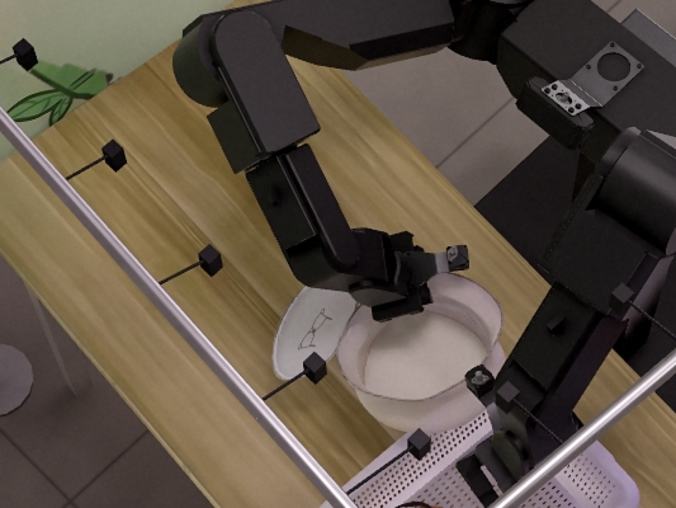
**Question:** How far off is the spot at (85, 495) from whoever took this picture?
(A) 21 feet (B) 6 feet (C) 11 feet
**Answer:** C

**Question:** Work out how far the spot at (398, 20) is from the camera's viewpoint.
(A) 4 feet (B) 8 feet (C) 14 feet
**Answer:** B

**Question:** What distance is the spot at (576, 424) from the camera at?
(A) 3 feet (B) 27 feet (C) 7 feet (D) 14 feet
**Answer:** C

